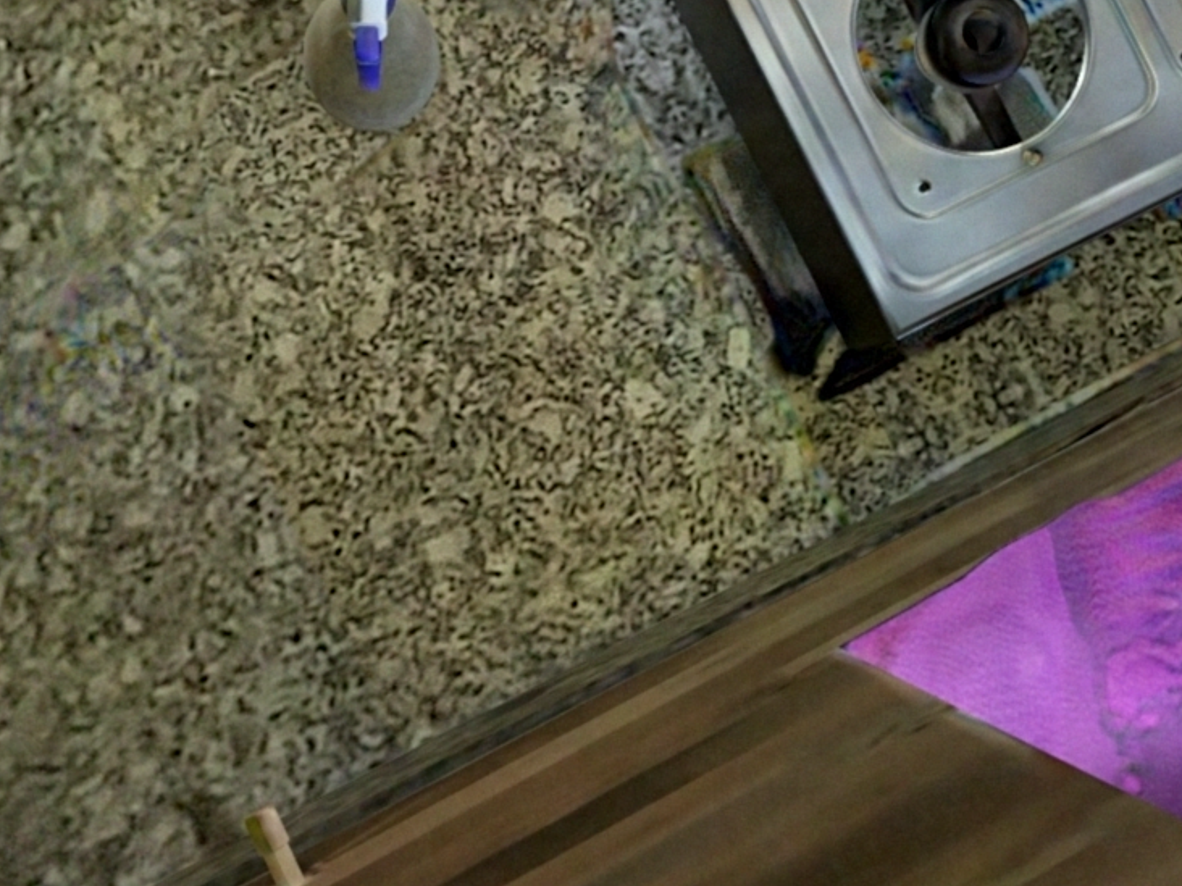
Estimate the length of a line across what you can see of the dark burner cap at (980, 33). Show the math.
True size: about 7.3 cm
Edge pixels: (925, 70), (1020, 7)
Size in pixels = sqrt((1020 - 925)^2 + (70 - 7)^2) = 114 px
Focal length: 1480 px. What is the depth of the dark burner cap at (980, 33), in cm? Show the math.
Depth = focal length * true size / size in pixels = 1480 * 7.3 / 114 = 94.8 cm
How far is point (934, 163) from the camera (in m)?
0.97
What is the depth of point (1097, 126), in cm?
98.8
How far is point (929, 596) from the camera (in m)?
0.81
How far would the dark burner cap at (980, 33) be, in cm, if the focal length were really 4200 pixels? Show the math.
Depth = focal length * true size / size in pixels = 4200 * 7.3 / 114 = 268.9 cm
